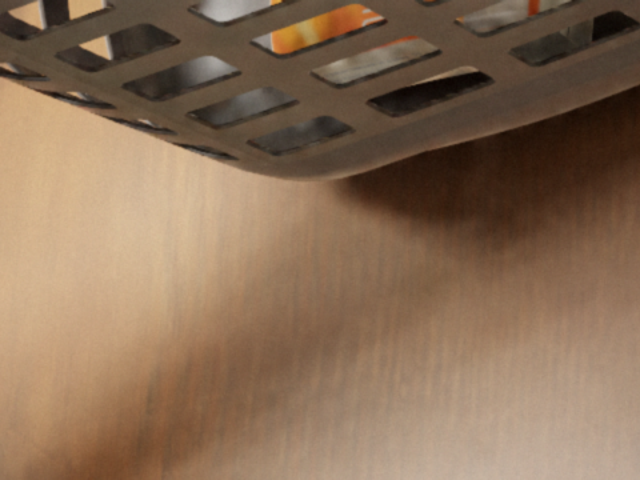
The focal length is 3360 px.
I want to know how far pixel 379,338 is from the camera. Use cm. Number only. 78.0
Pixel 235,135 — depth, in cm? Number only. 73.7
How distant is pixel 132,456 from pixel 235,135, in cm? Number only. 10.7
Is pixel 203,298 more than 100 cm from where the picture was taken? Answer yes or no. No
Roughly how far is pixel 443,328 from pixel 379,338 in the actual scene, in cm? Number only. 1.7
